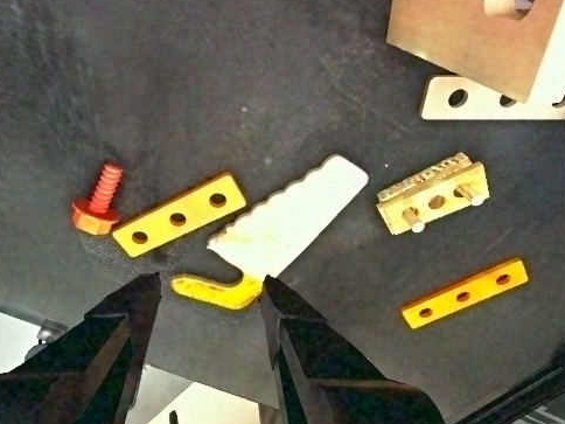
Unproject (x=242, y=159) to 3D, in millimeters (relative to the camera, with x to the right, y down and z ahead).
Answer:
(-31, -39, 283)

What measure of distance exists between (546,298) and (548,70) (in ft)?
1.119

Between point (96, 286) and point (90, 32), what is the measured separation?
214mm

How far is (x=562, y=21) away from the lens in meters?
0.135

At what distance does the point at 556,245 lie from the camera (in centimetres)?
37.9

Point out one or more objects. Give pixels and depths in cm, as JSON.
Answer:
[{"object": "orange flat strip", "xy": [515, 273], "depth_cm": 38.4}, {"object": "wooden block", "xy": [469, 174], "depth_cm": 29.6}, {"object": "flat wooden strip", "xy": [487, 99], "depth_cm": 28.3}, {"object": "red slotted toy screw", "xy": [98, 221], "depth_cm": 25.5}]

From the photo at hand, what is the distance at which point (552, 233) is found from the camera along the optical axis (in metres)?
0.369

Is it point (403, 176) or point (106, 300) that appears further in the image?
point (403, 176)

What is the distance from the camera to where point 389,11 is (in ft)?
0.803

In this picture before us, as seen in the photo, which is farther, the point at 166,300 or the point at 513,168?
the point at 166,300

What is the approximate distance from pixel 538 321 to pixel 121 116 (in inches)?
17.32

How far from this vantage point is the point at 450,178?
297mm

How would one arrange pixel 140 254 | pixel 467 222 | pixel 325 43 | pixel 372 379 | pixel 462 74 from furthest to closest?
pixel 467 222 > pixel 140 254 > pixel 325 43 > pixel 462 74 > pixel 372 379

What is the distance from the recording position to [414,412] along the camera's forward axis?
75mm

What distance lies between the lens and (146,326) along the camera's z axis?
12.6 centimetres

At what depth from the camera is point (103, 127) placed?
0.828 ft

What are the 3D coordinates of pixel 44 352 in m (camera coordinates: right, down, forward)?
(-0.059, 0.035, 0.090)

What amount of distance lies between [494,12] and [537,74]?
38 mm
